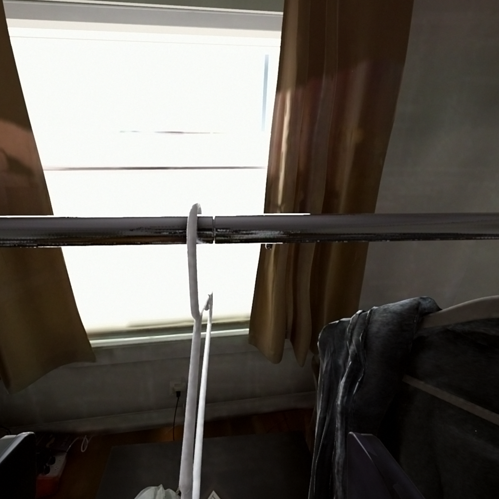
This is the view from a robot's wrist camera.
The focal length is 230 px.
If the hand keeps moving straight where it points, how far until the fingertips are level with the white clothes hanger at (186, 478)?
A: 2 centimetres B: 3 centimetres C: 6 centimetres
C
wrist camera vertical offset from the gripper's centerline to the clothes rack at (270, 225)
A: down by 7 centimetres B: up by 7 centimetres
B
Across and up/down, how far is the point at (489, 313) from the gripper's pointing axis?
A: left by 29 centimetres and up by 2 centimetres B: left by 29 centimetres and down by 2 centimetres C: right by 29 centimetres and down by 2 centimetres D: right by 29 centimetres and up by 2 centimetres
C
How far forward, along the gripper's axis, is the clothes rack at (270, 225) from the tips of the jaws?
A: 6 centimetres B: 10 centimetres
B
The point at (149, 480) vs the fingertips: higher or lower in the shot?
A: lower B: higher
A
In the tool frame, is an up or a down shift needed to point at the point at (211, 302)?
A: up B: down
B
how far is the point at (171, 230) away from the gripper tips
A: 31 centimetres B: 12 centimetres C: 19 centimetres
B
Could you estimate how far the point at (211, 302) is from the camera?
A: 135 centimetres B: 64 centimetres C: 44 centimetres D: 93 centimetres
C
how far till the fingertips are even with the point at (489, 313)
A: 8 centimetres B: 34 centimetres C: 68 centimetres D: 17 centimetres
D
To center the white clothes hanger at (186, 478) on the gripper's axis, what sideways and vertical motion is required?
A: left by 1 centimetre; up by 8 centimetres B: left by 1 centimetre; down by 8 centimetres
B
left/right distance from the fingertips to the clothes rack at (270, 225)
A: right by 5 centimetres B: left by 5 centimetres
A
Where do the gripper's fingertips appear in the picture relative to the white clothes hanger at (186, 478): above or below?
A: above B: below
A
